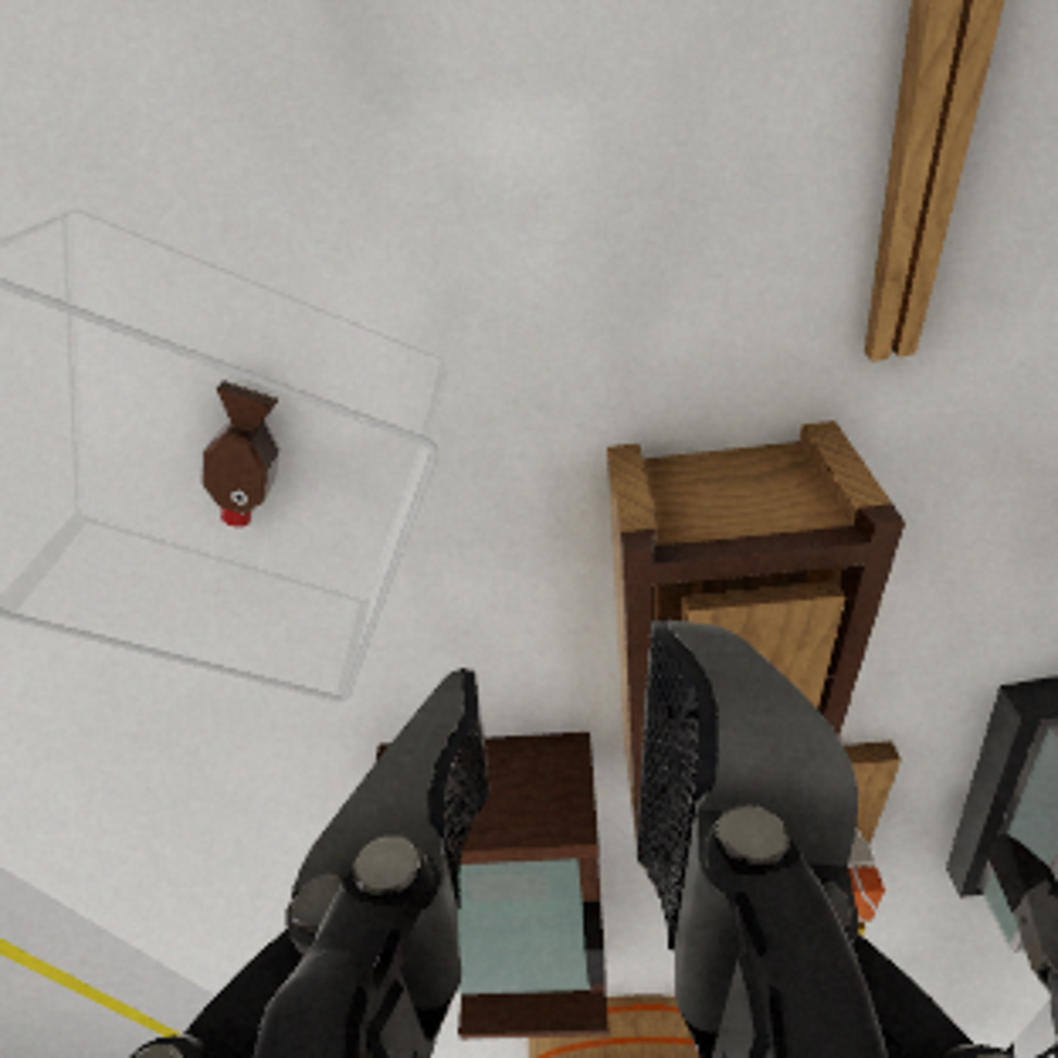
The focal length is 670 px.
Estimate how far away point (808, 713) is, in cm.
8.5
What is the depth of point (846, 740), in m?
0.279
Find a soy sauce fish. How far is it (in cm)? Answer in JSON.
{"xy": [235, 476], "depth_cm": 17.4}
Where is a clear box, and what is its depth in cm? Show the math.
Location: (76, 415)
Opposite edges: (83, 637), (220, 268)
Apparent size = √((220 − 83)² + (637 − 268)²) = 394 px
Physical size ≈ 9.9 cm
Distance from the camera = focal length × physical size / apparent size = 670 × 9.9 / 394 = 16.8 cm
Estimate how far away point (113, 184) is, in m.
0.143
